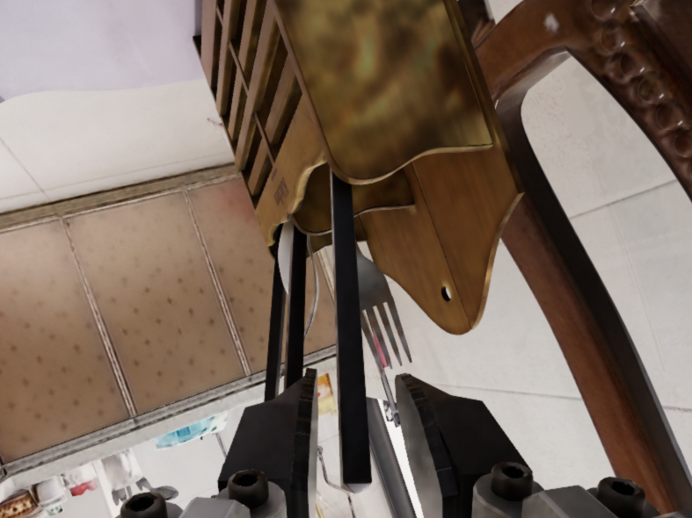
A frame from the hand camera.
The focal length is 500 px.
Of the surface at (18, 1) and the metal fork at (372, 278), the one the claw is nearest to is the metal fork at (372, 278).
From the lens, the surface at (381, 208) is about 23.6 centimetres away.
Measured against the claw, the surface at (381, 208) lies right.
